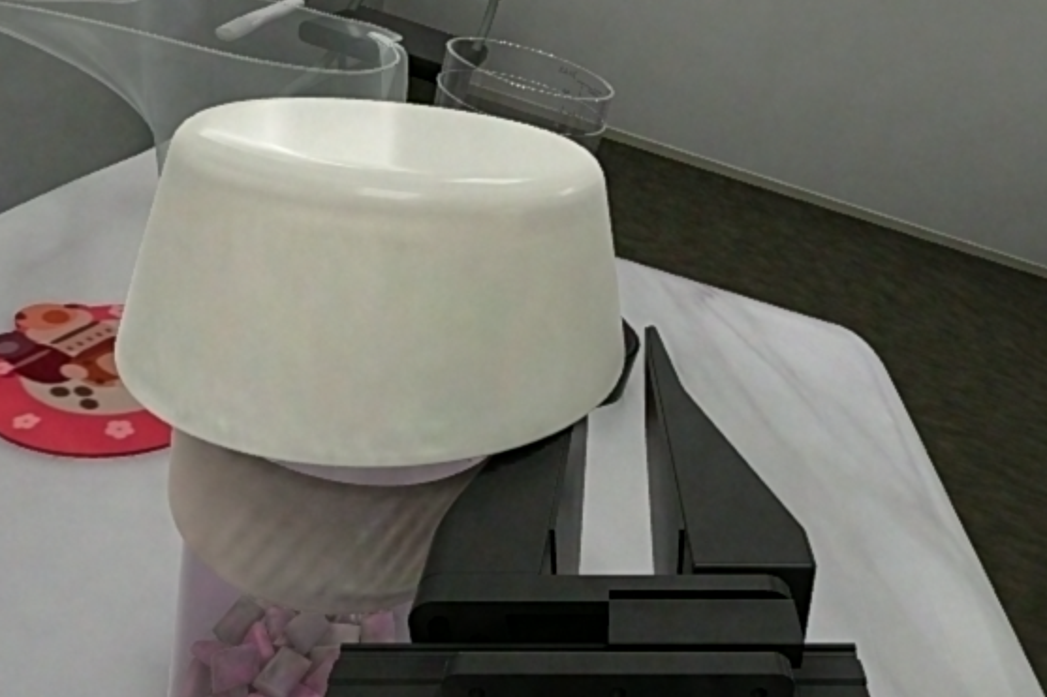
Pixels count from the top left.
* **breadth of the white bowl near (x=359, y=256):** 9.5 centimetres
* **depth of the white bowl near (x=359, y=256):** 12.3 centimetres
